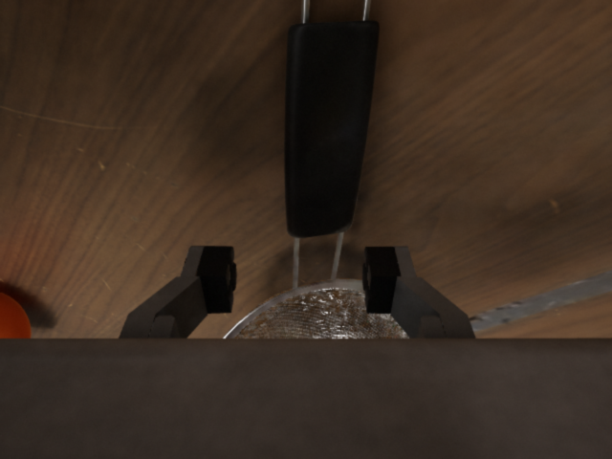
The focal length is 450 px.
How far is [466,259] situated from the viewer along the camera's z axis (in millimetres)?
233

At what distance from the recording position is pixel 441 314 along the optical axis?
0.128m

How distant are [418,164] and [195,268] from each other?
0.341ft

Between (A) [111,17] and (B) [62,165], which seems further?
(B) [62,165]

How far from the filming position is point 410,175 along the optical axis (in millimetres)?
197

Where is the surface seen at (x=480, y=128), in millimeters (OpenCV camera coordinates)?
(67, -39, 173)

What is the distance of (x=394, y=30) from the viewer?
0.150 meters

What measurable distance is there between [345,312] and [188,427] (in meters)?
0.208

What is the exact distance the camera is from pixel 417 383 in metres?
0.102

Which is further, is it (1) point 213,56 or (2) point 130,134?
(2) point 130,134

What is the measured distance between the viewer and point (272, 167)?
0.683 feet

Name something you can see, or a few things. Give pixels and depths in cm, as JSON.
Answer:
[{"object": "sieve", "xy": [333, 131], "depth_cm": 16.5}]

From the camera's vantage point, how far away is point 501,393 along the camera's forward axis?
10.0 centimetres

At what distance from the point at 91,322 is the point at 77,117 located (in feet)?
0.771

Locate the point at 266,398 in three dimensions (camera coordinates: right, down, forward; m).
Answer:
(-0.009, 0.037, 0.099)

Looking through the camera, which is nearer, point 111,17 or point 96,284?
point 111,17

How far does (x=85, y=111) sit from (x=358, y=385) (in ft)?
0.572

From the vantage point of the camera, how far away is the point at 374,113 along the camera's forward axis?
17.6 centimetres
